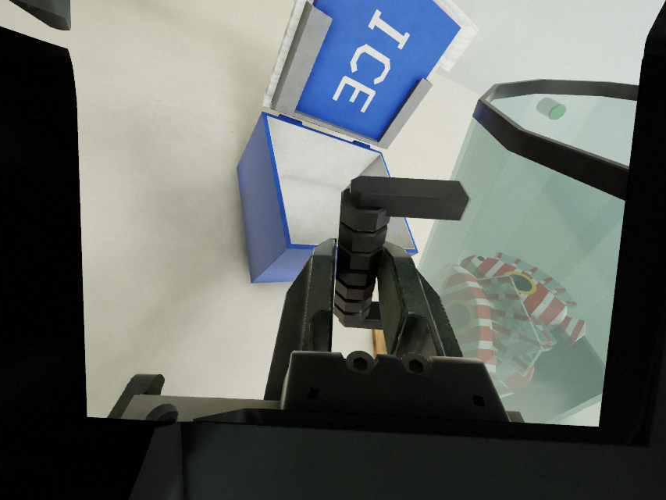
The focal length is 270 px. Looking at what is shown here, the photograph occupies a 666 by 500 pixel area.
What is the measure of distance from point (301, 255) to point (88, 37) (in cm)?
26.6

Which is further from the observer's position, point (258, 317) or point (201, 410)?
point (258, 317)

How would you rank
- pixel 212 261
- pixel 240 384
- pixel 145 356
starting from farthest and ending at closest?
pixel 212 261, pixel 240 384, pixel 145 356

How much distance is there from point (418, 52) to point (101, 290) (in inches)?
10.87

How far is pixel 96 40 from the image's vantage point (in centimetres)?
22.6

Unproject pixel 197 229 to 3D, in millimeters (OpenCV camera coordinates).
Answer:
(-107, -17, 209)

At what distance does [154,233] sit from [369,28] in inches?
8.13

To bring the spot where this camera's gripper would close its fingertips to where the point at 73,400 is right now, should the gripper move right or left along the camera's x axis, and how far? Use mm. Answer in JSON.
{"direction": "left", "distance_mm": 26}

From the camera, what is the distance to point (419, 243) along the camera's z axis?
14.95 inches

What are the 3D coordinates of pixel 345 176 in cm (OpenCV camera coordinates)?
(1.3, -8.3, 30.3)

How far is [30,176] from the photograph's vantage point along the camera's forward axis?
0.045 ft

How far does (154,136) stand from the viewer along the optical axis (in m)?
0.220

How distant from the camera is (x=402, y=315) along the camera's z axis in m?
0.080

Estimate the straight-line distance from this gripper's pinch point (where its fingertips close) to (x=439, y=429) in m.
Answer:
0.101

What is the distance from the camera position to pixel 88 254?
0.535ft

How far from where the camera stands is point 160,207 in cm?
19.9

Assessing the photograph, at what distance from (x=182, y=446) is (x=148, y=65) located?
0.337 m

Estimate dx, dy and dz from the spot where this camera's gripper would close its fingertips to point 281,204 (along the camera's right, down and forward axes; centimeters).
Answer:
(-4.5, -2.7, 5.0)

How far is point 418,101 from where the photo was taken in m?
0.239

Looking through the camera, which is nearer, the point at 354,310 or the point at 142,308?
the point at 354,310

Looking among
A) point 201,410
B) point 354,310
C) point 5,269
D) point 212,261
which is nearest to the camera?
point 5,269

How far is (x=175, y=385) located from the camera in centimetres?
16.1

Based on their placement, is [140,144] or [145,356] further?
[140,144]

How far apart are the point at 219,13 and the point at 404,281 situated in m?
0.437

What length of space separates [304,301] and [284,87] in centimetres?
16.8

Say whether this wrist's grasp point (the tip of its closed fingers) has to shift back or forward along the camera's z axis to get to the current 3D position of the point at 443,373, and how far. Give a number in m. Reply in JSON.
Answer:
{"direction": "back", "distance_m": 0.081}

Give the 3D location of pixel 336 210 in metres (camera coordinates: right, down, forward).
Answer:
(0.003, -0.045, 0.301)
